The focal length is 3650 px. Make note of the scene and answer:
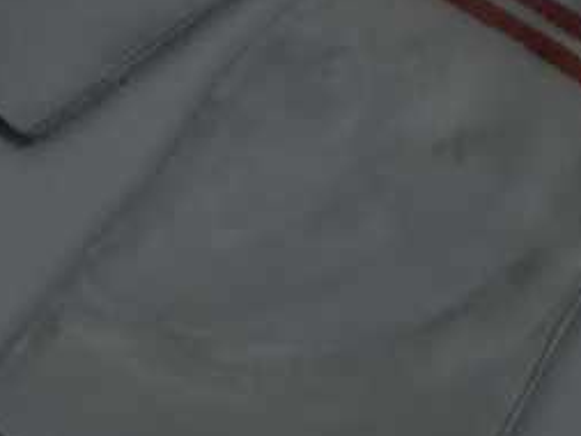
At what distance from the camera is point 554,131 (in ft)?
4.16

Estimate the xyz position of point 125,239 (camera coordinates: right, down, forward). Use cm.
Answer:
(-5.5, 0.7, 122.4)

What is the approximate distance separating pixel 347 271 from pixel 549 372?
7.5 cm

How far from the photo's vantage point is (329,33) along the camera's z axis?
50.21 inches

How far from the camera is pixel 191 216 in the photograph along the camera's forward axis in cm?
123.3

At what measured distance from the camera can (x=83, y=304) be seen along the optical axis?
1.21 meters

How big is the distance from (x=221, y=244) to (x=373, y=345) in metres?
0.06

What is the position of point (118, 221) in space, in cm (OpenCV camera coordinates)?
(-5.8, 0.1, 122.6)

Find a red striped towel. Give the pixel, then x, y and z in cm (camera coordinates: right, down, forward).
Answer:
(389, 267), at (3.3, 1.7, 123.4)

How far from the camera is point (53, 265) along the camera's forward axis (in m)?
1.22

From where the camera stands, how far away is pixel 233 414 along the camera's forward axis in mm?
1200

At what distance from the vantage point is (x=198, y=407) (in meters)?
1.20

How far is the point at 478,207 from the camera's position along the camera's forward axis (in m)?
1.25
